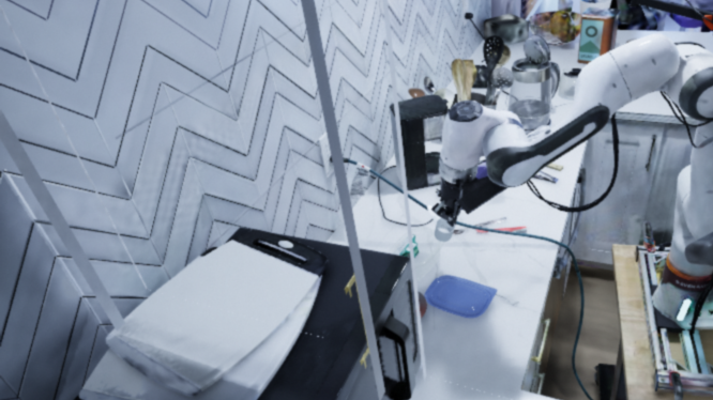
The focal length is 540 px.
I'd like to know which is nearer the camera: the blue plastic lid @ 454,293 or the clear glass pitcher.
the blue plastic lid
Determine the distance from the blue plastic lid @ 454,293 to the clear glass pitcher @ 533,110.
about 0.87 meters
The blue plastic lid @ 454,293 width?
about 0.16 meters
